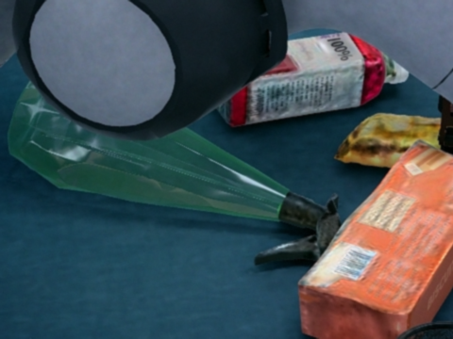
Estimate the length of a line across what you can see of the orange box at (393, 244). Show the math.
Physical size ≈ 10.3 cm
Endpoints: (352, 213), (452, 289)
Size in the image = √((452 - 352)² + (289 - 213)²) = 126 px
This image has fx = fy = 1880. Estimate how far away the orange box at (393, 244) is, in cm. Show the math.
Distance from the camera = focal length × physical size / size in the image = 1880 × 10.3 / 126 = 153.7 cm
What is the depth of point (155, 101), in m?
0.79
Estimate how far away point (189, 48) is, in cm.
78.0
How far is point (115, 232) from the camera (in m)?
1.59
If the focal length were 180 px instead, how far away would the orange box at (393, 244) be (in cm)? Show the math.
Distance from the camera = focal length × physical size / size in the image = 180 × 10.3 / 126 = 14.7 cm
